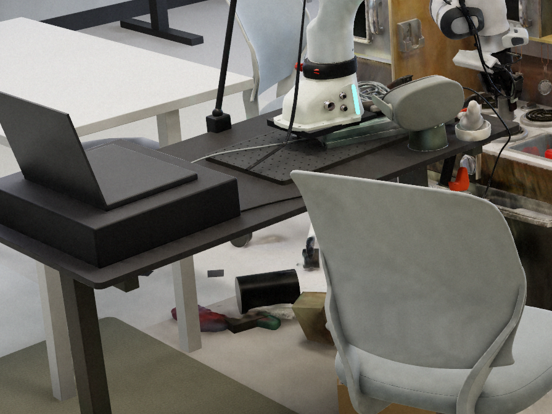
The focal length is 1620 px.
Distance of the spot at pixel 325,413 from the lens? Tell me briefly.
Somewhere near 407 centimeters.
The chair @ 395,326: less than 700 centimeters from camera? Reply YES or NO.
YES
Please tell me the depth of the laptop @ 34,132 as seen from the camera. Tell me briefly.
I'd say 339 centimeters.
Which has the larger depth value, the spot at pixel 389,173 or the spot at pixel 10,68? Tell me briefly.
It's the spot at pixel 10,68.
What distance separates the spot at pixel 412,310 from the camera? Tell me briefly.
315 centimeters or so.
